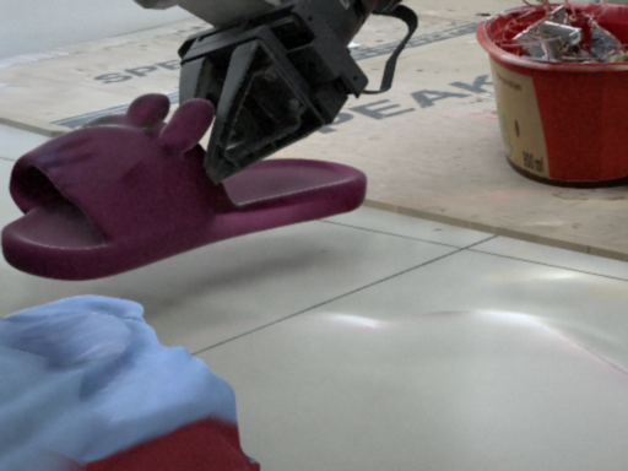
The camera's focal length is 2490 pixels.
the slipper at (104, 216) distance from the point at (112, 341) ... 23 cm
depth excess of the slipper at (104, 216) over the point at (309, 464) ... 19 cm
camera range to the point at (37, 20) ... 213 cm
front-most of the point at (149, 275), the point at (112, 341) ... The point at (112, 341)
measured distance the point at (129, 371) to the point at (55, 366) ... 3 cm
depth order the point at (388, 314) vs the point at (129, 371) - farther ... The point at (388, 314)
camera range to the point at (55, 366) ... 106 cm
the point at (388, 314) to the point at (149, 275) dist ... 16 cm
